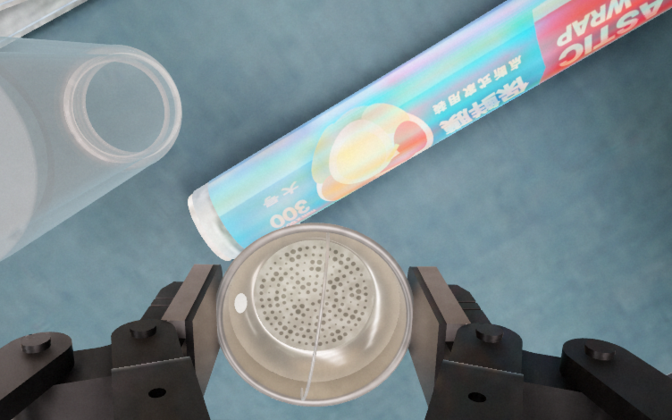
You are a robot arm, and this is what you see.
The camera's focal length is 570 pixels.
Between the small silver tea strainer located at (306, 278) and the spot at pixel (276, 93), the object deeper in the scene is the spot at pixel (276, 93).
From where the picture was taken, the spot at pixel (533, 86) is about 30.2 cm away.
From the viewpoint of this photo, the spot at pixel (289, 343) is 16.2 cm away.
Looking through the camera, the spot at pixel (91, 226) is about 34.6 cm away.
